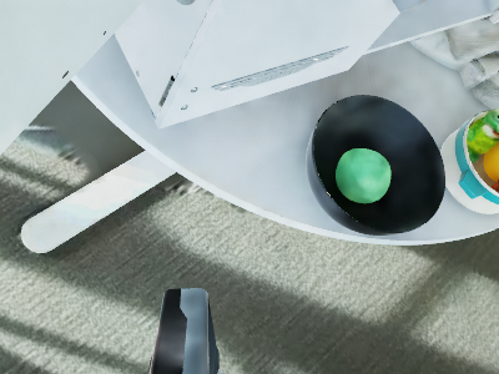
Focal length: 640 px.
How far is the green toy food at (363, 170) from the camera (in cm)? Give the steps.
True size ≈ 6.2 cm
Opposite edges: (363, 148), (363, 203)
Apparent size = 203 − 148 = 55 px
Distance from the camera = focal length × true size / apparent size = 640 × 6.2 / 55 = 72.1 cm
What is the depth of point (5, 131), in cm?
26.6
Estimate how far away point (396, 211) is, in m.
0.767
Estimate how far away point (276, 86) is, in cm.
68.6
